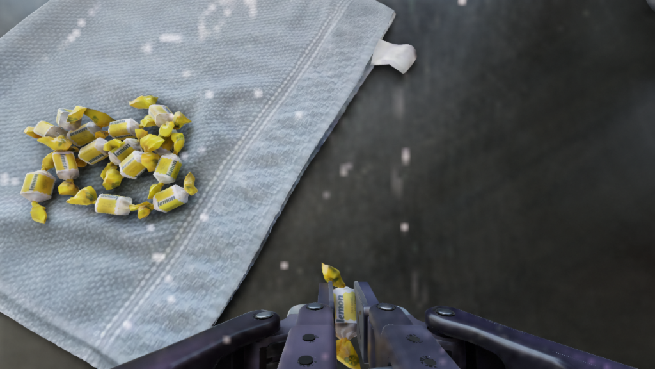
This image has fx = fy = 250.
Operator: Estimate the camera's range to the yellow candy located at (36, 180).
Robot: 0.195 m.
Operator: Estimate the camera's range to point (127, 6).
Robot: 0.280 m.
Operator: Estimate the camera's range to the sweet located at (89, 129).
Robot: 0.211 m.
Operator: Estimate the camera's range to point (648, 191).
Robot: 0.230 m.
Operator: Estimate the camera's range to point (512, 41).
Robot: 0.285 m.
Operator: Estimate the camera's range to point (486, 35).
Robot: 0.287 m.
